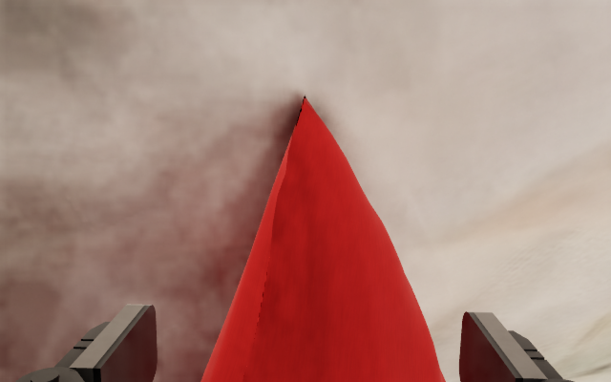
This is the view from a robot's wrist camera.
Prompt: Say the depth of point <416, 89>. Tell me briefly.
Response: Depth: 20.3 cm.

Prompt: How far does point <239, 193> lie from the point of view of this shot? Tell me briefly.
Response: It's roughly 22.9 cm from the lens.

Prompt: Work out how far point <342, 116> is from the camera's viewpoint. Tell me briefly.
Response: About 20.6 cm.

